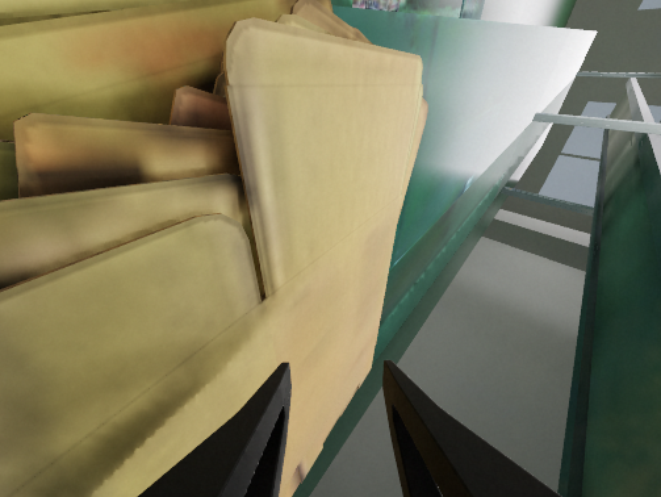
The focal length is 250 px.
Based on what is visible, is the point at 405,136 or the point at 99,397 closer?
the point at 99,397

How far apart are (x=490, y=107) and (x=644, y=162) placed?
39.93 inches

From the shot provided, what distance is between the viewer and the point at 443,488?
5.0cm

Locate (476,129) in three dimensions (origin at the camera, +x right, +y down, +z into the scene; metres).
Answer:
(0.364, -0.297, 0.621)

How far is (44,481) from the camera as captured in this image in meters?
0.065

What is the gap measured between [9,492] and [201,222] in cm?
7.7

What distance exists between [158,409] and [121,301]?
47 millimetres

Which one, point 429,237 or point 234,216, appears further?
point 429,237

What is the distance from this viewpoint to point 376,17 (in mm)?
224

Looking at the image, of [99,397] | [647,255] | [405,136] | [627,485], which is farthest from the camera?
[647,255]

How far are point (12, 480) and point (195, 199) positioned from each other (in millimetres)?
80

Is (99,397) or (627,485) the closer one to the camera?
(99,397)

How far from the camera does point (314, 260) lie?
0.455ft

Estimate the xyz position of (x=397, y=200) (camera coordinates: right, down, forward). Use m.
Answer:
(0.059, -0.042, 0.220)

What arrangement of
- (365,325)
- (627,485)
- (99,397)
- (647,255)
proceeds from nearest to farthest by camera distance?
(99,397) → (365,325) → (627,485) → (647,255)

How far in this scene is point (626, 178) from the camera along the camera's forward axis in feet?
4.190

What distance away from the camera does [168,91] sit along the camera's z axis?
9.0 centimetres

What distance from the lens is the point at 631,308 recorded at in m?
0.690

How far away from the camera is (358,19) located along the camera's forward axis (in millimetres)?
209

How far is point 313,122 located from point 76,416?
0.389 ft

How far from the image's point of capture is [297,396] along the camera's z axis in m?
0.182

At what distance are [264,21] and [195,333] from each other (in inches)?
3.99

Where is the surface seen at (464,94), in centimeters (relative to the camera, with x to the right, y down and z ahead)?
(25.0, -28.8, 46.3)
